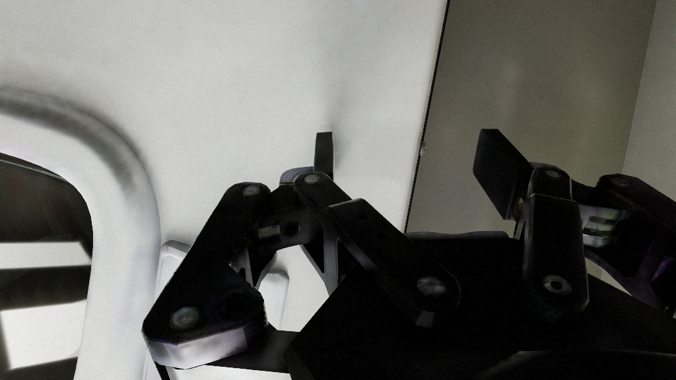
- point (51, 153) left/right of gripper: left
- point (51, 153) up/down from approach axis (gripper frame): down: 1.6 cm
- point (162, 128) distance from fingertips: 12.1 cm
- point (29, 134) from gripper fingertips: 19.5 cm
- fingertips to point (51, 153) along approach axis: 3.1 cm
